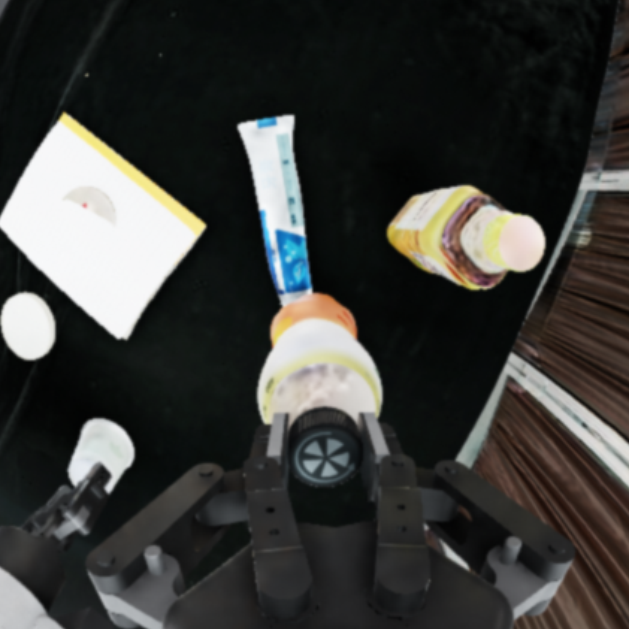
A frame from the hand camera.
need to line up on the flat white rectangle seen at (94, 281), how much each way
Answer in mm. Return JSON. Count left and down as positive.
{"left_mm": 219, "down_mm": -38}
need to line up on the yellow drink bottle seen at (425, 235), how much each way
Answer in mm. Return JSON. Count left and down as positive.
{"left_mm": -71, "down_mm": -83}
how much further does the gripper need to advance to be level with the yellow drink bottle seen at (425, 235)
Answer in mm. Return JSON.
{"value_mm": 109}
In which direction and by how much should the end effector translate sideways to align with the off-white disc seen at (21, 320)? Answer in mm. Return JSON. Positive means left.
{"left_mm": 331}
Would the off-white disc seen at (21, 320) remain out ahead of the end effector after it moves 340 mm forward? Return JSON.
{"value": false}
